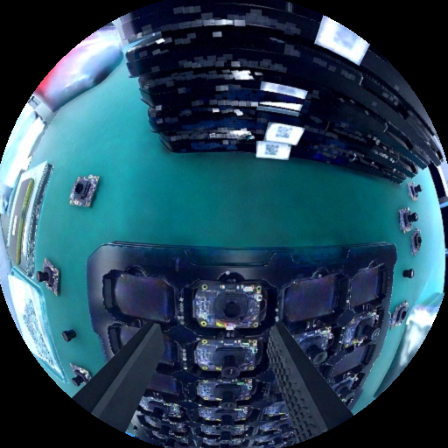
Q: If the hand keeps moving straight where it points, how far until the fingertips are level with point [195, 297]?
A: 41 mm
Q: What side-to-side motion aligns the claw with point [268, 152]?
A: 50 mm right
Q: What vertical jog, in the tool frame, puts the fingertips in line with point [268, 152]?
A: 136 mm up
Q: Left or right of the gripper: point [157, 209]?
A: left
